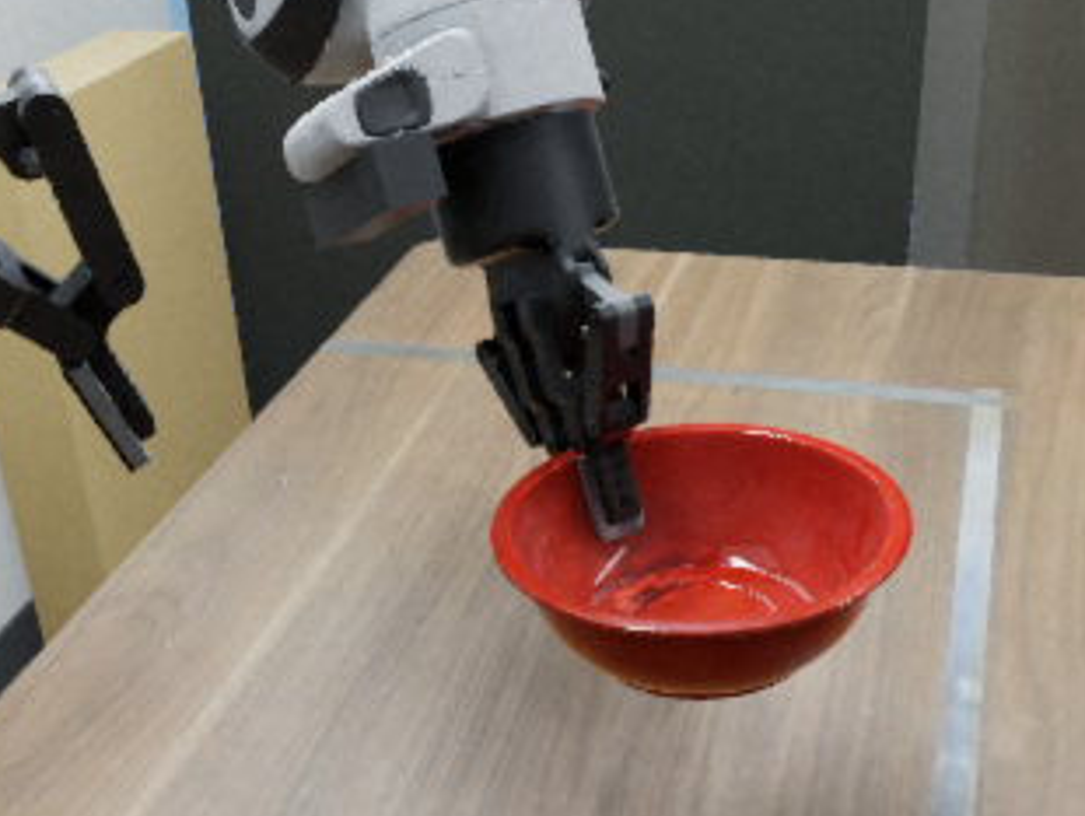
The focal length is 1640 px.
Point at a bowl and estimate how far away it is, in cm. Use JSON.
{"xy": [715, 593], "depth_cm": 69.0}
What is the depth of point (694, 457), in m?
0.712
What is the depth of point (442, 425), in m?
1.058
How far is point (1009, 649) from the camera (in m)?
0.820
